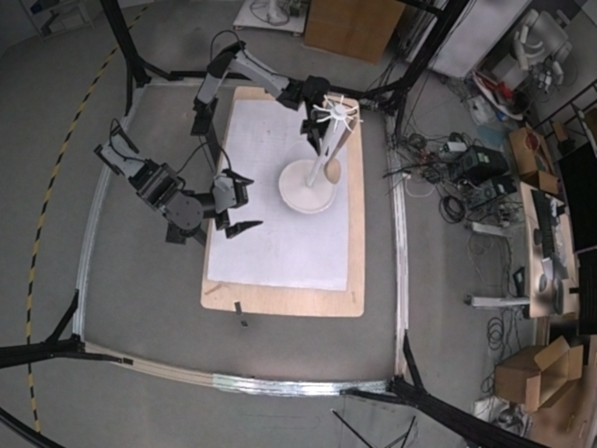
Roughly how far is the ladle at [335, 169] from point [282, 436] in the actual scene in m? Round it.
1.6
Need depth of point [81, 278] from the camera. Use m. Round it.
1.3
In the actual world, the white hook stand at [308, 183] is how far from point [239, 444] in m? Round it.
1.6
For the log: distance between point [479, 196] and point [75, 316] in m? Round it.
3.0
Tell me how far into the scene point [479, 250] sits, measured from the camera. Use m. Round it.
1.8
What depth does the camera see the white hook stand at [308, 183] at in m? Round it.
0.9
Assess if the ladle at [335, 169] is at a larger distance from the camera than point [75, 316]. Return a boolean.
False
